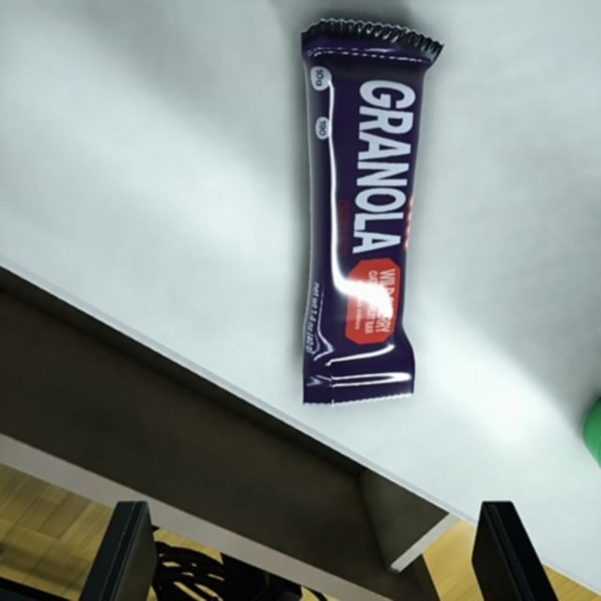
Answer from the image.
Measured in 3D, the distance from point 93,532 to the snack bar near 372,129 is 152 centimetres.
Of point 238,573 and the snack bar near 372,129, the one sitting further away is point 238,573.
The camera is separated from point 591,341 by 25 centimetres.
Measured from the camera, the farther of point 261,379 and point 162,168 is point 261,379.
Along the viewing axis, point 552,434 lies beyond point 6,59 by 11 centimetres.
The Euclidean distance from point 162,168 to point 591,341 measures 20 centimetres.
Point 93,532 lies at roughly 142 centimetres from the camera.
